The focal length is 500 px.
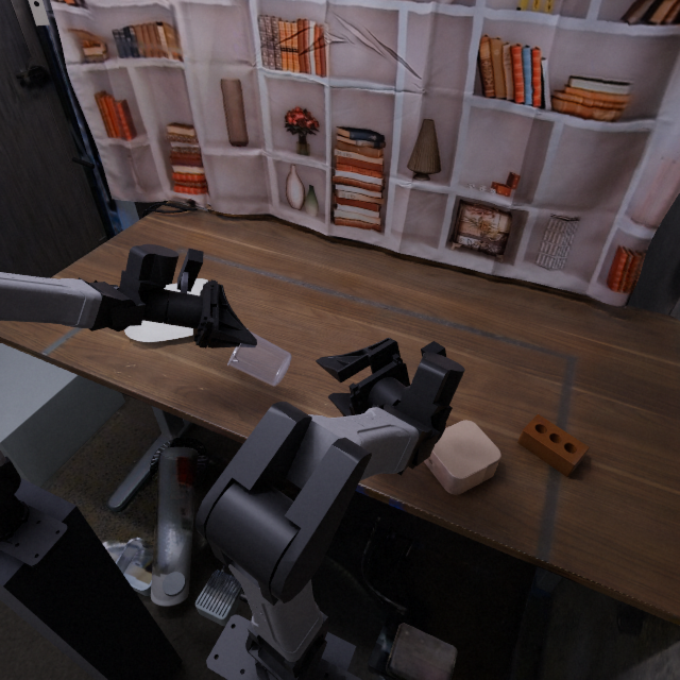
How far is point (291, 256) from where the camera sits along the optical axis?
1365 mm

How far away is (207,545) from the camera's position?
1654 millimetres

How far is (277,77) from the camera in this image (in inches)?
46.95

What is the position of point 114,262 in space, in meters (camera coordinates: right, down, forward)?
(-0.604, -0.206, 1.333)

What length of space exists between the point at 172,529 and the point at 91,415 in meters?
0.754

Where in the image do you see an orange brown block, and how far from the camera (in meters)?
(550,452), 0.869 meters

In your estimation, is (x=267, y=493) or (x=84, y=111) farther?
(x=84, y=111)

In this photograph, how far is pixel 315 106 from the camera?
3.933ft

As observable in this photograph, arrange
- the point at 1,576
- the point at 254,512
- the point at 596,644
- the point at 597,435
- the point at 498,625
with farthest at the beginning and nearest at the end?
the point at 498,625 → the point at 596,644 → the point at 597,435 → the point at 1,576 → the point at 254,512

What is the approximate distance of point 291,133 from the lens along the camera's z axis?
1.271 m

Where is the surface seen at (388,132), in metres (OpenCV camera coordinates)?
(0.113, -0.484, 1.160)

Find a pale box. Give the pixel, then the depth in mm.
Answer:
(472, 462), 827 mm

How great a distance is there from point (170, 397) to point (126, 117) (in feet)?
3.031

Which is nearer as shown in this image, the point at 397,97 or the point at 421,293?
the point at 397,97

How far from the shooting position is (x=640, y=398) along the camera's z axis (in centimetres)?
100.3

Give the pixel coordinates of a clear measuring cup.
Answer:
(262,361)

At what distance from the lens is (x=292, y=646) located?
51.1 centimetres

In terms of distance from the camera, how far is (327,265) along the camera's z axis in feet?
4.388

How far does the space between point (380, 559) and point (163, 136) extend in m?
1.465

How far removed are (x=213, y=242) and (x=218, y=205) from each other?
0.148 metres
